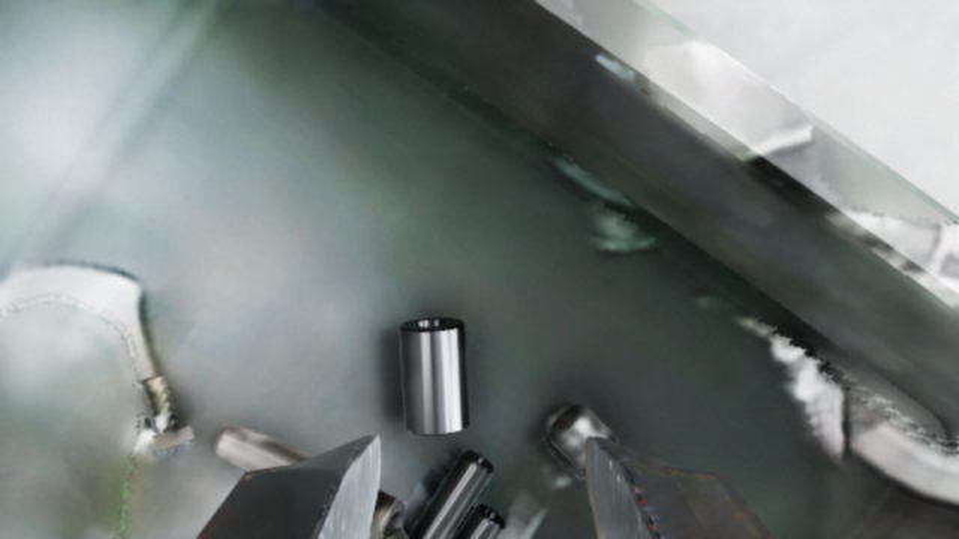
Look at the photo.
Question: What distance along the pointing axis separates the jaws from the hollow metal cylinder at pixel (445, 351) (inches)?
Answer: 2 in

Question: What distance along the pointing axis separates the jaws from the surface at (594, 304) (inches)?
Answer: 3 in

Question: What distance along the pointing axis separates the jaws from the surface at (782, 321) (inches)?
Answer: 3 in

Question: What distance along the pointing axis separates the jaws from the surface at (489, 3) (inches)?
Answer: 1 in

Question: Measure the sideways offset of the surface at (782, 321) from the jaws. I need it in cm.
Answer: 7 cm to the right

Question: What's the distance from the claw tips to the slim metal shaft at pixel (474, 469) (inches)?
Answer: 3 in

